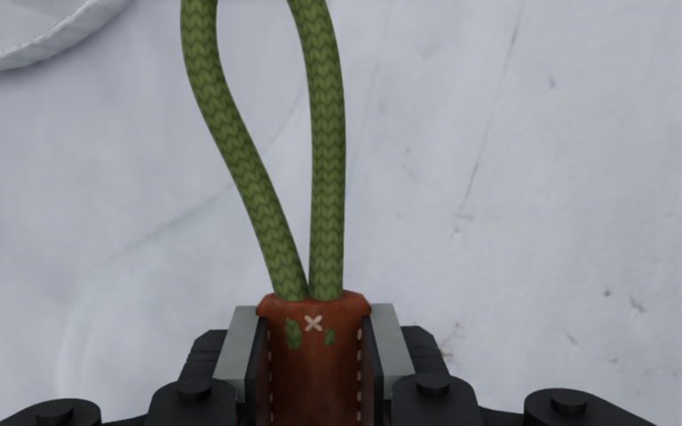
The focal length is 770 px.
* **camera-to-green cord keychain at [325, 364] distance (cm):** 14.6
* **dist pixel [586, 169] to the green cord keychain at [325, 364] (cm):** 11.1
* **depth at pixel [34, 100] (cm):** 24.2
* **pixel [456, 0] z distance from camera (cm):** 22.0
